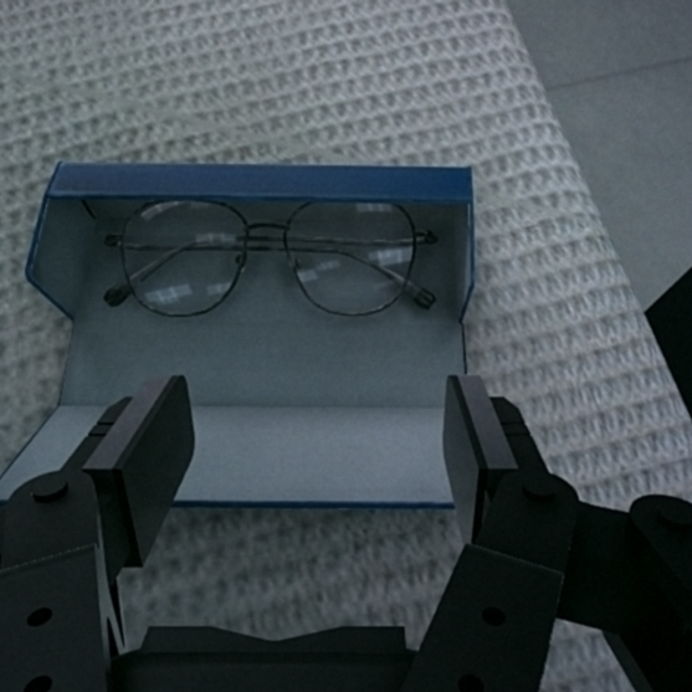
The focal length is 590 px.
The lateral shift required before the jaws line up with point [483, 337] is 59 mm right.
In the tool frame, point [5, 447]'s up/down displacement from the approach line is 55 mm down.
For alignment with point [196, 389], the direction of travel is left.
Taken left-right from the claw, point [5, 447] is located 122 mm left.
From the viewpoint of this photo, point [196, 389] is 223 mm away.
